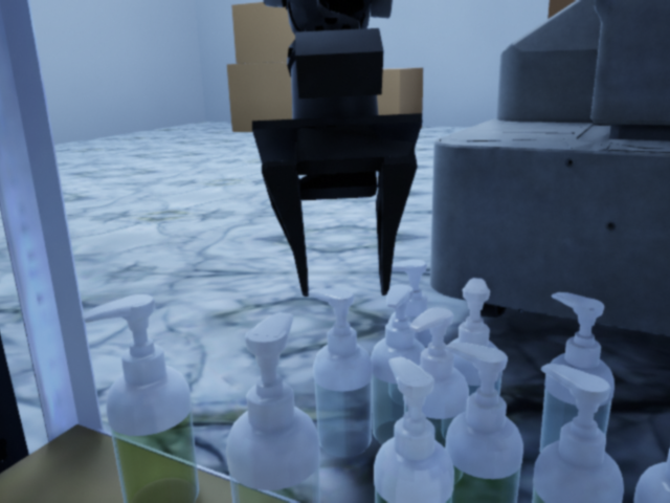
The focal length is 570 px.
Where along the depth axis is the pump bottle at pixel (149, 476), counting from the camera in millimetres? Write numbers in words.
three hundred sixty-nine millimetres

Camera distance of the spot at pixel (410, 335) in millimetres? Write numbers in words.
five hundred fourteen millimetres

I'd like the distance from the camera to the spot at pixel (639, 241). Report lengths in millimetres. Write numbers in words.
five hundred eighty-six millimetres

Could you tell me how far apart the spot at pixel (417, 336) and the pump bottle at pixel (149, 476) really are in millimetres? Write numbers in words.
two hundred ninety-four millimetres

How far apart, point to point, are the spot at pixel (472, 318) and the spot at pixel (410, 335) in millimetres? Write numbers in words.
fifty-seven millimetres

